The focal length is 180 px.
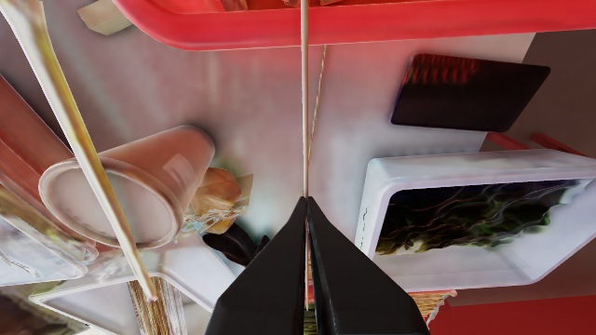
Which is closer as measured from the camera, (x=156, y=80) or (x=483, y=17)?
(x=483, y=17)

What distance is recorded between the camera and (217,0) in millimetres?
157

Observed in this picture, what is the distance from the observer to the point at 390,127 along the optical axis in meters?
0.244

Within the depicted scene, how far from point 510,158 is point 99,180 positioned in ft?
1.417

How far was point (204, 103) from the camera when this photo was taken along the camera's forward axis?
0.721 feet

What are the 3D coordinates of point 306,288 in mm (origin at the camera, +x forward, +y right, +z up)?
(162, 8, -111)

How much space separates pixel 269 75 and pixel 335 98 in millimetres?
85

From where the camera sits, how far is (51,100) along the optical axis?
0.087 metres

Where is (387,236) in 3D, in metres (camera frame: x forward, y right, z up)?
(0.282, 0.144, -0.111)

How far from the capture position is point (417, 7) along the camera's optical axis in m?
0.097

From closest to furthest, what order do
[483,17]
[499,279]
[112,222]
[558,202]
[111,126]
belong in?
[483,17] < [112,222] < [111,126] < [558,202] < [499,279]

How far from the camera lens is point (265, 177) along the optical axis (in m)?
0.280

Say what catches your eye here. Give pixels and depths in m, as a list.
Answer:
- wooden skewer [304,76]: 0.074 m
- white plastic bin [562,233]: 0.263 m
- drink cup [158,180]: 0.131 m

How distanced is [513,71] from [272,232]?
1.352ft

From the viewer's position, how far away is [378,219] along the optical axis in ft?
0.682

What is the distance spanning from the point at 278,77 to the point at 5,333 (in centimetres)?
68.8

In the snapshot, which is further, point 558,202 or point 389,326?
point 558,202

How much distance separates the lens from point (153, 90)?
210mm
